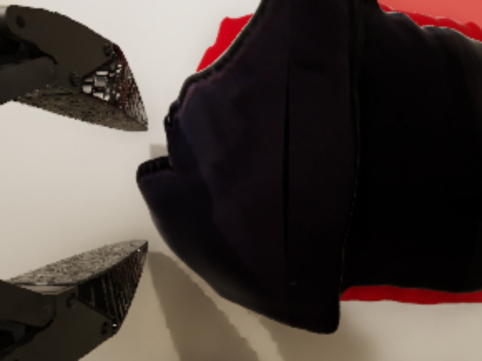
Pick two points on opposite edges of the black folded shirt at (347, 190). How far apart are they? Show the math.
Physical span ~ 13.7 cm
Edge pixels: (289, 325), (419, 26)
Span in the image = sqrt((419 - 289)**2 + (325 - 26)**2) = 326 px
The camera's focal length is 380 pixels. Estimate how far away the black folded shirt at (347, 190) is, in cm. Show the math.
Distance = focal length * physical span / span in the image = 380 * 13.7 / 326 = 16.0 cm
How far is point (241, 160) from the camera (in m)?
0.140
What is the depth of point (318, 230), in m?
0.134
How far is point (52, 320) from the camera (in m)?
0.111
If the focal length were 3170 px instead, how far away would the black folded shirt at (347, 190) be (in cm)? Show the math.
Distance = focal length * physical span / span in the image = 3170 * 13.7 / 326 = 133.2 cm
